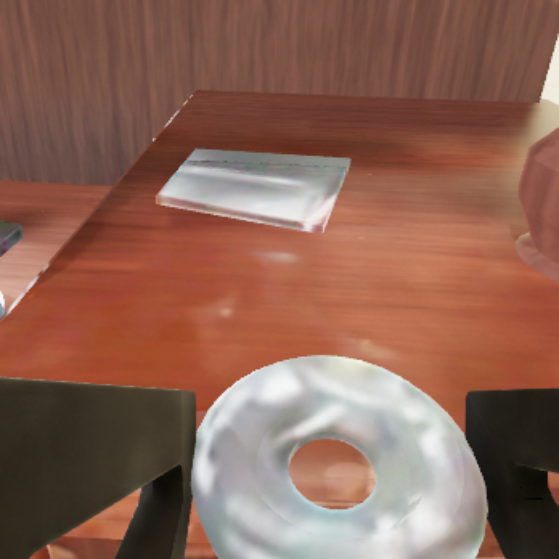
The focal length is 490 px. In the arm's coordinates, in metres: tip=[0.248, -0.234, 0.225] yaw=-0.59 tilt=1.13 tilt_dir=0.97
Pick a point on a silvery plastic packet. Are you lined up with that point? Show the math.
Silvery plastic packet: at (318, 183)
Going straight down, the gripper lands: below the image
Error right in the image ≈ 0.018 m
Error up in the image ≈ 0.166 m
Image right, in the arm's axes = (cos(yaw), sin(yaw)) = (cos(-0.59), sin(-0.59)) = (0.831, -0.556)
Image up, in the arm's axes = (-sin(yaw), cos(yaw)) = (0.556, 0.831)
Move = error right × image right + error up × image up = 0.018 × (0.831, -0.556) + 0.166 × (0.556, 0.831) = (0.107, 0.128) m
New position = tip + move = (0.248, -0.234) + (0.107, 0.128) = (0.355, -0.106) m
Length of the move = √(0.107² + 0.128²) = 0.167 m
Lined up (within 0.02 m)? 0.167 ≥ 0.02, so no
